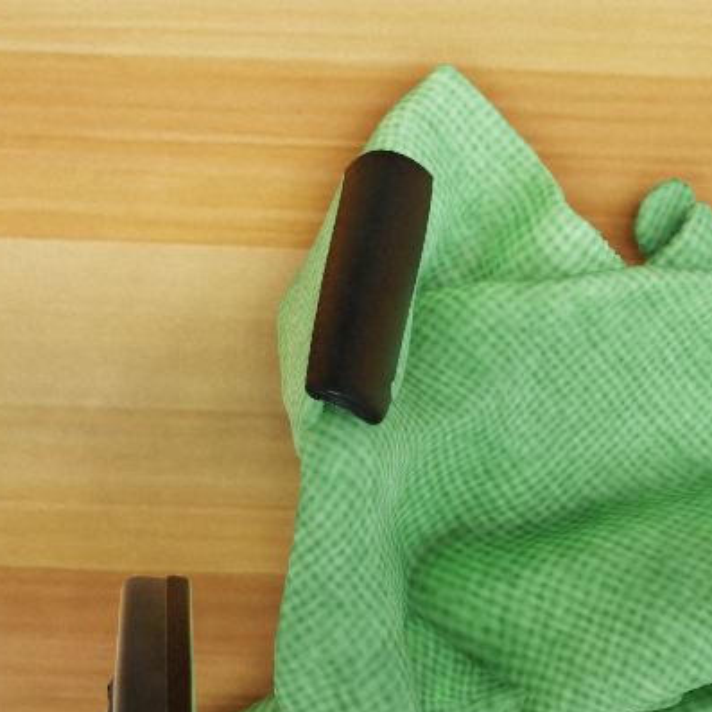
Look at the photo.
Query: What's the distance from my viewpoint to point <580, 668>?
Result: 0.224 metres
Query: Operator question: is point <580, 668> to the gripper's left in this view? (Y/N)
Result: N
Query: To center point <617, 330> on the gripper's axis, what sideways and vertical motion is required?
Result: 0.037 metres to the right, 0.012 metres up
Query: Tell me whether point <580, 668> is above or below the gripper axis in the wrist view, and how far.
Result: 0.031 metres down
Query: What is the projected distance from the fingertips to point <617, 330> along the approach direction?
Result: 0.079 metres
